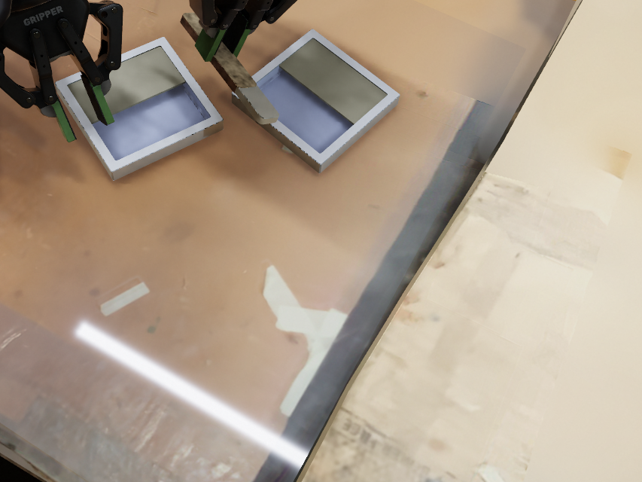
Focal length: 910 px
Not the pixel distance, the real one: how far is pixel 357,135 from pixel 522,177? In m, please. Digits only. 0.167
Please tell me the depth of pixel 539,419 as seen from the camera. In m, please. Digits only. 0.771
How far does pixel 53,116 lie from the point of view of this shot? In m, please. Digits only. 0.821
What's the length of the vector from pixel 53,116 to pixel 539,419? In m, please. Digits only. 0.501
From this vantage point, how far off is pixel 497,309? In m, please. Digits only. 0.817
